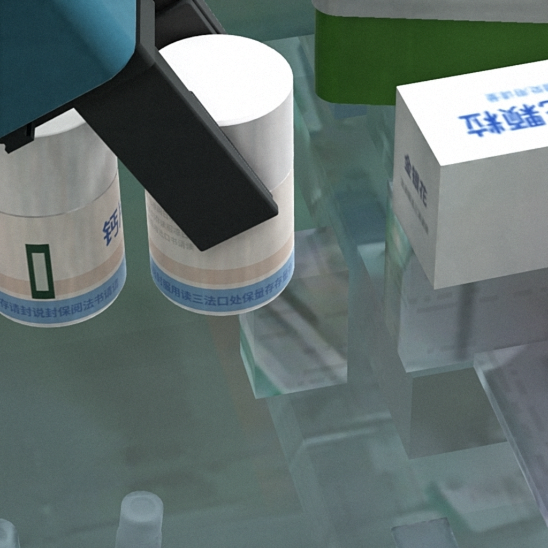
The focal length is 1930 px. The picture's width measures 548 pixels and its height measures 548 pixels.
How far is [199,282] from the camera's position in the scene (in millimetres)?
521

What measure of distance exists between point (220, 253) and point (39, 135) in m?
0.06

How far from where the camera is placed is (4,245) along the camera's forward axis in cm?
50.9

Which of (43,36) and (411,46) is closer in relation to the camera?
(43,36)

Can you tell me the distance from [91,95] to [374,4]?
157 mm

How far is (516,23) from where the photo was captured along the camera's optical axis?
578mm

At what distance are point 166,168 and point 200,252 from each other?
38 millimetres

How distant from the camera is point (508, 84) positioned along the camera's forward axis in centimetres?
53.6

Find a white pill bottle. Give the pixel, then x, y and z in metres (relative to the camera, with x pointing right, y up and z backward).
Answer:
(67, 286), at (-0.055, -0.003, -0.517)

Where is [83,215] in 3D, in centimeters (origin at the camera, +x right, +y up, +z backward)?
(-5.0, 1.5, -50.5)

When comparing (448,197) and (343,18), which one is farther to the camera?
(343,18)

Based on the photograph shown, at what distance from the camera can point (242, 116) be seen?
0.49m

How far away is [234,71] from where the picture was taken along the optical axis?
502 mm

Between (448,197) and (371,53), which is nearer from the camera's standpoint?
(448,197)

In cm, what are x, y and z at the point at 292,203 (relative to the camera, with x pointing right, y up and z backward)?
(0.5, 1.9, -52.3)

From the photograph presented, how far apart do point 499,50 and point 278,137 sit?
114 mm

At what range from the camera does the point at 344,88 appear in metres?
0.60

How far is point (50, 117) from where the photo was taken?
1.461 ft
